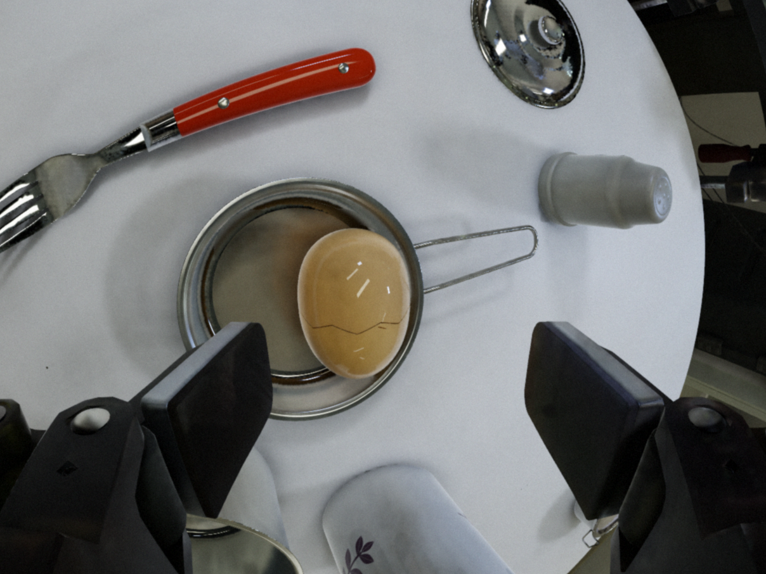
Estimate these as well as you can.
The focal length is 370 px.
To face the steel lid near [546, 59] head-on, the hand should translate 9 cm right and 12 cm up.
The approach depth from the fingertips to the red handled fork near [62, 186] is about 4 cm.
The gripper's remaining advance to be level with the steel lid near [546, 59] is 13 cm.
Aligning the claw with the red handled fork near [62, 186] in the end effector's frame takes 14 cm left and 5 cm up.
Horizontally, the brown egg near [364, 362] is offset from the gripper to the left.
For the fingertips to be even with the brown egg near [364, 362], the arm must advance 5 cm.
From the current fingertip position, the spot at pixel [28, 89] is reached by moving 16 cm left, 10 cm up and 3 cm forward.
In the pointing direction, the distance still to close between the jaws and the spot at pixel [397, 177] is 10 cm.
